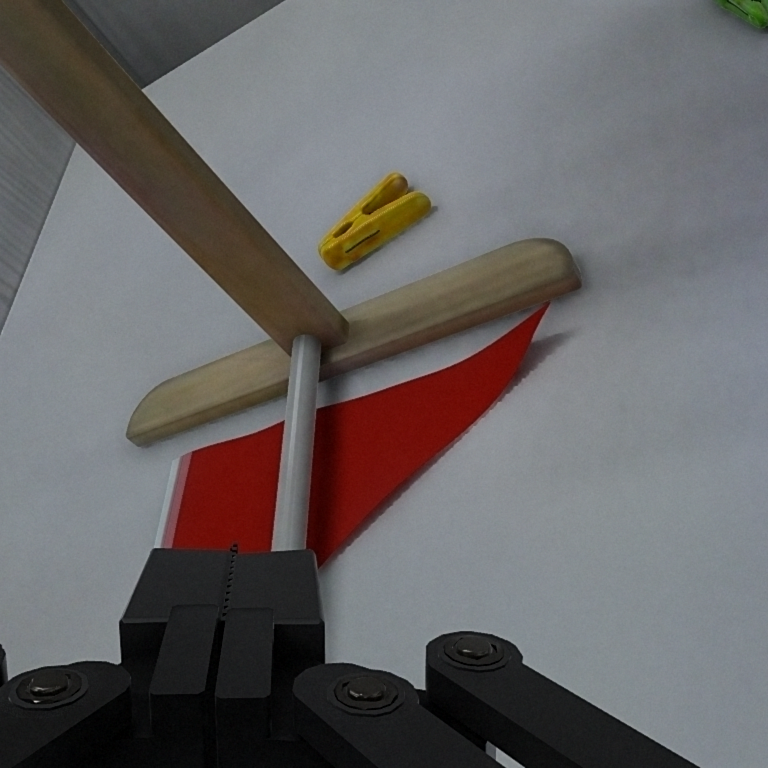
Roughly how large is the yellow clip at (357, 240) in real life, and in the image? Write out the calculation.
Physical span ≈ 5.0 cm
Edges: (329, 266), (409, 193)
Span in pixels = √((409 − 329)² + (266 − 193)²) = 108 px
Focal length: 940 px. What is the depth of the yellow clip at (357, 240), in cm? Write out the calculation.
Distance = focal length × physical span / span in pixels = 940 × 5.0 / 108 = 43.5 cm
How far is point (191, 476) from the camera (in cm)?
42.1
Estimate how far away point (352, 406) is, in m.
0.387
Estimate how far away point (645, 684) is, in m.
0.255
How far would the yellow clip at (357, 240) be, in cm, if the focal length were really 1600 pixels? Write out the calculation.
Distance = focal length × physical span / span in pixels = 1600 × 5.0 / 108 = 74.1 cm
